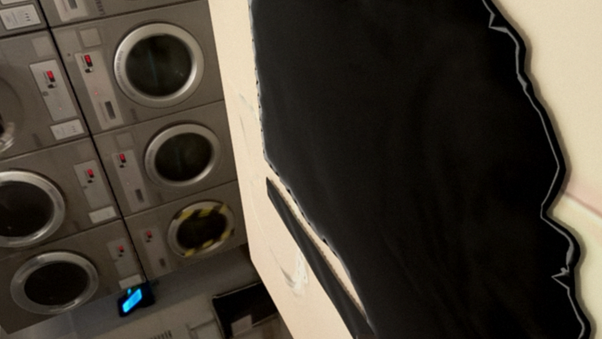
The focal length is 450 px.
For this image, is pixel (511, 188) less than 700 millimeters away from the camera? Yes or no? yes
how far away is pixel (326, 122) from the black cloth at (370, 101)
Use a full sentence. The segment joining the black cloth at (370, 101) and pixel (326, 122) has a length of 103 millimeters.
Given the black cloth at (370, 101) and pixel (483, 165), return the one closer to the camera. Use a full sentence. Of the black cloth at (370, 101) and pixel (483, 165), the lower depth value goes to pixel (483, 165).
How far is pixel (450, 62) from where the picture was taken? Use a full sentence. The z-distance from the camera to pixel (450, 62) is 294 millimeters.
